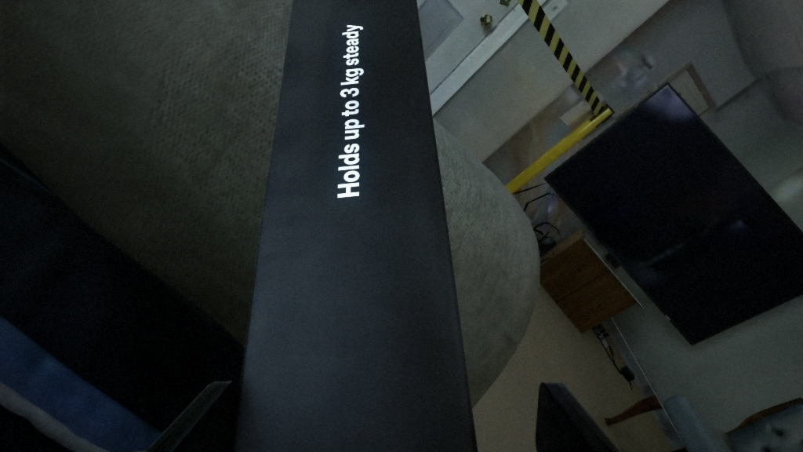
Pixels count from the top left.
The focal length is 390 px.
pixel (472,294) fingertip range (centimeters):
25.2
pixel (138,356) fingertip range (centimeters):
10.6
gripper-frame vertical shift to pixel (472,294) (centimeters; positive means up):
-3.8
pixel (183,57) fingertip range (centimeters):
23.3
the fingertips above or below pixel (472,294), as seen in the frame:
below
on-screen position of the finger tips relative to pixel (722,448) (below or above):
above
